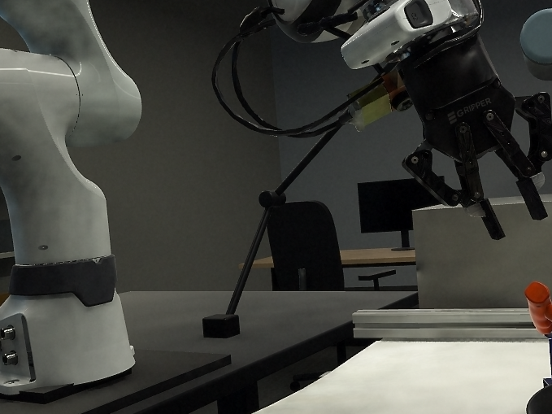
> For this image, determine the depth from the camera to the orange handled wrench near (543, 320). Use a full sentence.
The z-distance from the camera to the orange handled wrench near (543, 320) is 0.573 m.
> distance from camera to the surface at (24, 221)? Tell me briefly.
The camera depth at the surface at (24, 221) is 0.784 m.
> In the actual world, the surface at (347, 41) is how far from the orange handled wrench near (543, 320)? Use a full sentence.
Measured in 3D, the distance from the surface at (347, 41) to the orange handled wrench near (543, 320) is 0.297 m.
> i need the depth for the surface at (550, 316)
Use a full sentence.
The estimated depth of the surface at (550, 316) from the camera is 0.556 m.
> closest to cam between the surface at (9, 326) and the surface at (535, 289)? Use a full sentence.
Depth-wise, of the surface at (9, 326) and the surface at (535, 289), the nearer is the surface at (535, 289).
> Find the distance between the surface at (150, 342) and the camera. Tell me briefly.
The camera depth at the surface at (150, 342) is 1.106 m.
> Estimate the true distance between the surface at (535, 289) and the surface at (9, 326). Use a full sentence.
The surface at (9, 326) lies at a distance from the surface at (535, 289) of about 0.589 m.
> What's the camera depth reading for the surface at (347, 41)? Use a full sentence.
Along the camera's viewing axis, the surface at (347, 41) is 0.530 m out.
